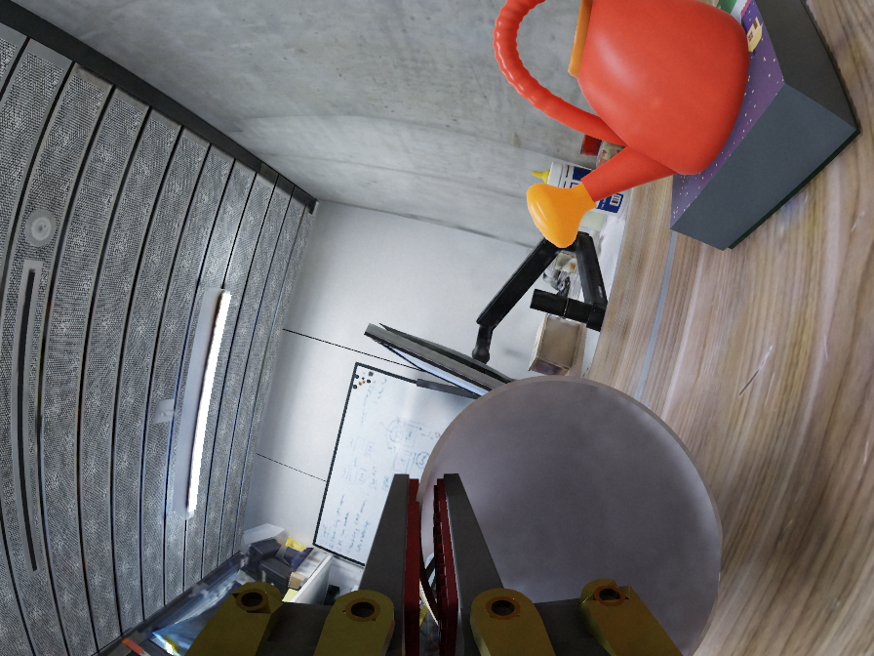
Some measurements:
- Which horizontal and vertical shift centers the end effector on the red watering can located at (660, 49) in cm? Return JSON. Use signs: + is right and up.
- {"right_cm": 12.5, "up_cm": 20.3}
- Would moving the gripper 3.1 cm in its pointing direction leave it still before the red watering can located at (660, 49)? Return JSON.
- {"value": true}
